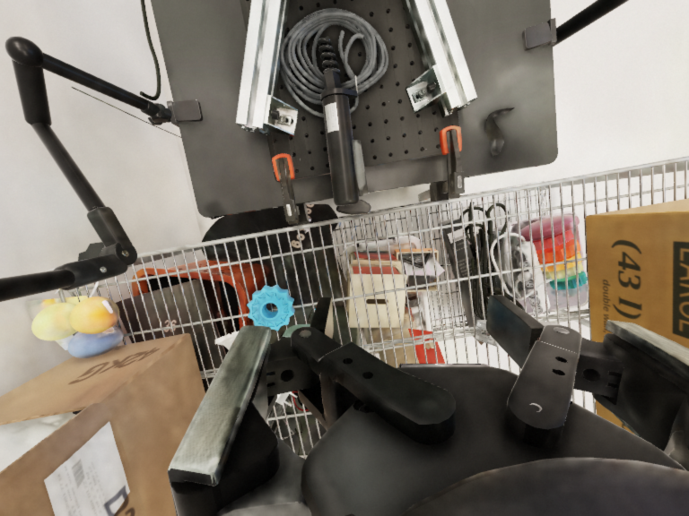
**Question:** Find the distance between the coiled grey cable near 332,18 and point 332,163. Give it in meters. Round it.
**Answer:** 0.21 m.

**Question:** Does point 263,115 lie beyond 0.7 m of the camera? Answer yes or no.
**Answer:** No.

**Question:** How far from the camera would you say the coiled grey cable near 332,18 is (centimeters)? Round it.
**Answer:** 41 cm.

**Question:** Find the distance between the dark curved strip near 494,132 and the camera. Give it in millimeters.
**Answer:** 450 mm.

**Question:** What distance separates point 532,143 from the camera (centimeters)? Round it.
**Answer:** 46 cm.

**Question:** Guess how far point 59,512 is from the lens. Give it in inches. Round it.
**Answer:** 11 in.

